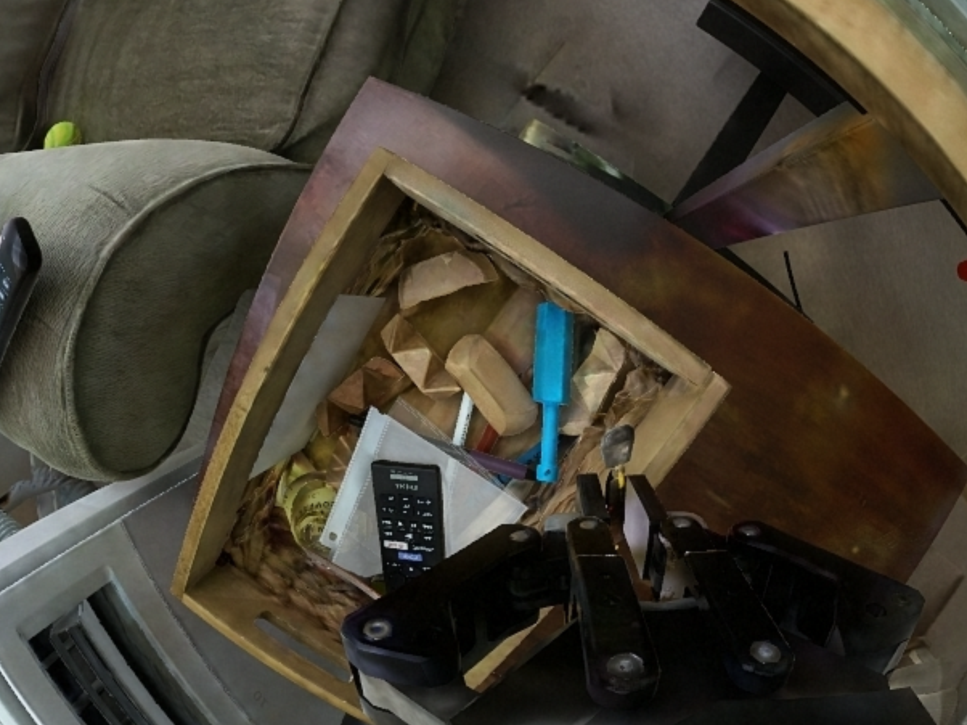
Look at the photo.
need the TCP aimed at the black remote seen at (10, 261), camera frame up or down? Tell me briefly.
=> Should be up.
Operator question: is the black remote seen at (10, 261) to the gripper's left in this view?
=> yes
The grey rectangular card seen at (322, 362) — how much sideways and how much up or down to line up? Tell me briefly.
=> 15.3 cm to the left and 3.5 cm up.
